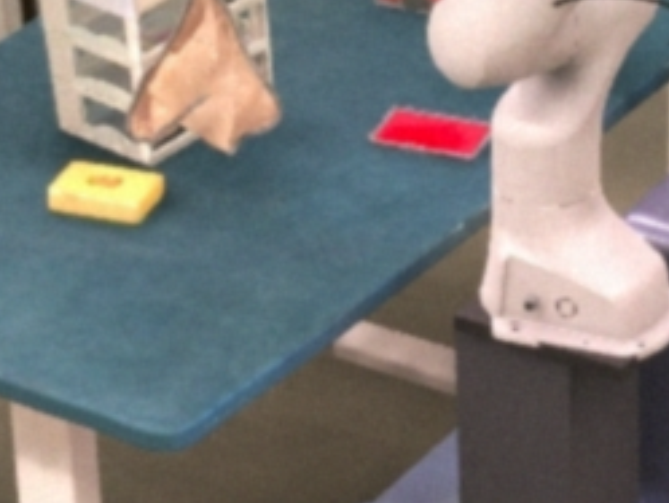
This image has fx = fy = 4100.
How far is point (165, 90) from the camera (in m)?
4.453
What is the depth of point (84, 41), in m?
4.544
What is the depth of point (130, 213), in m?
4.442
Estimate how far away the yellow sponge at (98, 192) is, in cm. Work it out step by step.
Physical span ≈ 12.1 cm
Edges: (51, 185), (160, 203)
Apparent span = √((160 − 51)² + (203 − 185)²) = 110 px
Depth = focal length × physical span ÷ apparent span = 4100 × 12.1 ÷ 110 = 451.0 cm
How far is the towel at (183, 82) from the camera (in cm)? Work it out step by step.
Physical span ≈ 14.9 cm
Edges: (126, 114), (246, 49)
Apparent span = √((246 − 126)² + (114 − 49)²) = 136 px
Depth = focal length × physical span ÷ apparent span = 4100 × 14.9 ÷ 136 = 449.2 cm
